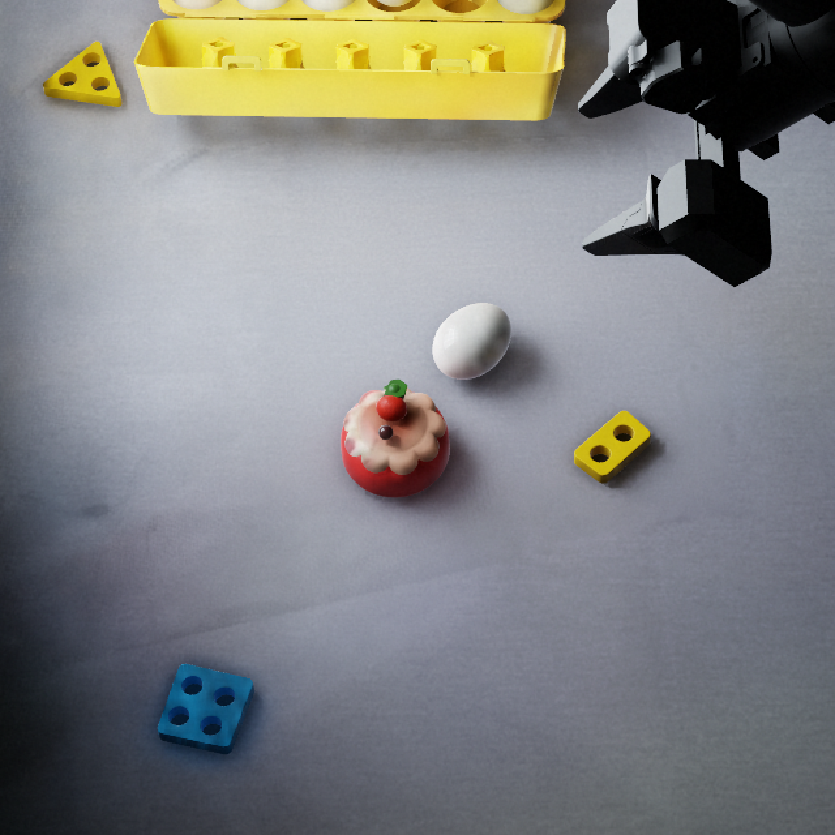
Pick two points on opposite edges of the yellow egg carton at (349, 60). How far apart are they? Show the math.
Actual size ~ 27.8 cm
Endpoints: (134, 60), (563, 60)
Size in the image = 563 - 134 = 429 px
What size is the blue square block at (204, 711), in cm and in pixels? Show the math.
Actual size ~ 4.7 cm
Endpoints: (196, 748), (215, 670)
Size in the image = sqrt((215 - 196)**2 + (748 - 670)**2) = 80 px
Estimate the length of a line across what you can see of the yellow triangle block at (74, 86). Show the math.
Actual size ~ 4.4 cm
Endpoints: (49, 96), (111, 72)
Size in the image = sqrt((111 - 49)**2 + (96 - 72)**2) = 66 px
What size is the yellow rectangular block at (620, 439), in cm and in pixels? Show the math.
Actual size ~ 4.6 cm
Endpoints: (584, 472), (640, 422)
Size in the image = sqrt((640 - 584)**2 + (472 - 422)**2) = 75 px
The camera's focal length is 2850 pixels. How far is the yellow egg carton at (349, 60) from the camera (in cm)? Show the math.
Distance = focal length * actual size / size in the image = 2850 * 27.8 / 429 = 184.7 cm
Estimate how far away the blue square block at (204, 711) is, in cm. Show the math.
Distance = focal length * actual size / size in the image = 2850 * 4.7 / 80 = 167.4 cm
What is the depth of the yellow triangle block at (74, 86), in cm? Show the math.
Distance = focal length * actual size / size in the image = 2850 * 4.4 / 66 = 190.0 cm
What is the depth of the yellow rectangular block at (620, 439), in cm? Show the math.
Distance = focal length * actual size / size in the image = 2850 * 4.6 / 75 = 174.8 cm
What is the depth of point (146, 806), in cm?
158.8
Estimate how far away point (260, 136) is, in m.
1.845
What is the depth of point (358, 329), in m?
1.759
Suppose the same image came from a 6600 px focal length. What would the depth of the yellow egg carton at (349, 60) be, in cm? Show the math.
Distance = focal length * actual size / size in the image = 6600 * 27.8 / 429 = 427.7 cm
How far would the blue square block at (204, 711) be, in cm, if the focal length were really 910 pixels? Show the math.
Distance = focal length * actual size / size in the image = 910 * 4.7 / 80 = 53.5 cm
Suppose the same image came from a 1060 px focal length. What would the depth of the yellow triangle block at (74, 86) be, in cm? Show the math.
Distance = focal length * actual size / size in the image = 1060 * 4.4 / 66 = 70.7 cm
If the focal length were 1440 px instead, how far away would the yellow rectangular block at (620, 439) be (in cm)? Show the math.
Distance = focal length * actual size / size in the image = 1440 * 4.6 / 75 = 88.3 cm
